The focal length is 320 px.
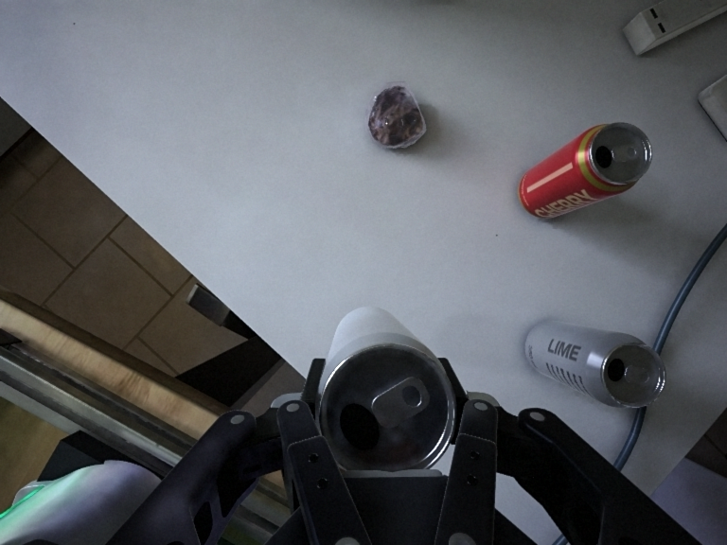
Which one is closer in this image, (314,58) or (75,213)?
(314,58)

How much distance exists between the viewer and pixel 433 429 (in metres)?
0.129

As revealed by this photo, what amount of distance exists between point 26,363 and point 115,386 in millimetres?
89

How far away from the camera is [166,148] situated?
39.6 centimetres

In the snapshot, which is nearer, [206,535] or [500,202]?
[206,535]

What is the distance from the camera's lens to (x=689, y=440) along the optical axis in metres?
0.389

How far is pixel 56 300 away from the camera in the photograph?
112.7 cm

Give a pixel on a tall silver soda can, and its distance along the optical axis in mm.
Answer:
[381, 409], 127 mm

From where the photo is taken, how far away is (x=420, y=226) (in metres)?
0.396

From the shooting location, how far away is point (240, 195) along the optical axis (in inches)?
15.54

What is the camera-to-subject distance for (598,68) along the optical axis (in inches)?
16.00

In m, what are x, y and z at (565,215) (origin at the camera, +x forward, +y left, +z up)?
(0.398, -0.250, 0.071)

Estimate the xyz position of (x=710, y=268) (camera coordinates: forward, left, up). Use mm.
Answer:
(398, -429, 5)

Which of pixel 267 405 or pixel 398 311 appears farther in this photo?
pixel 267 405

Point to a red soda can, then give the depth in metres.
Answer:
(580, 161), 0.286 metres

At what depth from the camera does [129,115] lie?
39.7cm

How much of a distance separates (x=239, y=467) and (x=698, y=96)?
2.027 ft

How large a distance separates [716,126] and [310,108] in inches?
20.06

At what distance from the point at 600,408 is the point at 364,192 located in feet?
1.273
